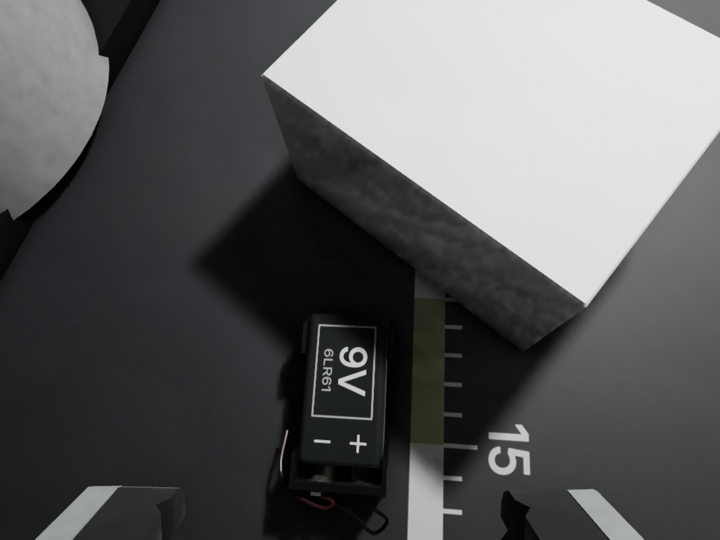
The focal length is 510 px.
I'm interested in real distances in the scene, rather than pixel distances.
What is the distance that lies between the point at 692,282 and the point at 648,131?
0.08 metres

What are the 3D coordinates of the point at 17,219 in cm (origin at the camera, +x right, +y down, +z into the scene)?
(-13.5, -2.0, 19.8)

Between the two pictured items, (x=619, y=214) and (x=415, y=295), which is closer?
(x=619, y=214)

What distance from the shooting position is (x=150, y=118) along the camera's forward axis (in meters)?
0.22

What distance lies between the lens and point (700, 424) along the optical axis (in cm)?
16.6

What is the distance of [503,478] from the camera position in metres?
0.17

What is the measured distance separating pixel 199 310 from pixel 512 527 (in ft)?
0.46

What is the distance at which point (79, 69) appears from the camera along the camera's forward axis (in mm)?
199

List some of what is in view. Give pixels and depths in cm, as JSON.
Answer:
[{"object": "small black battery pack", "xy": [343, 407], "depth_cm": 15.6}, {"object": "white box", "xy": [517, 161], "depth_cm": 13.0}]

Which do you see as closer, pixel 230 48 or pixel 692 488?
pixel 692 488

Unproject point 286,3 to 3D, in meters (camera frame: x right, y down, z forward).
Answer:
(-0.033, -0.121, 0.230)

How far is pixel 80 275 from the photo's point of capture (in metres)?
0.20

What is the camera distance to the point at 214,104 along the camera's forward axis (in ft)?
0.71

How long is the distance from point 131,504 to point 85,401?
4.96 inches

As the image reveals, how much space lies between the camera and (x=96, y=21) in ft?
0.71

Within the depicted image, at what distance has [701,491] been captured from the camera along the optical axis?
0.16 m

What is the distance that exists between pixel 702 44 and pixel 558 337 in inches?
3.76
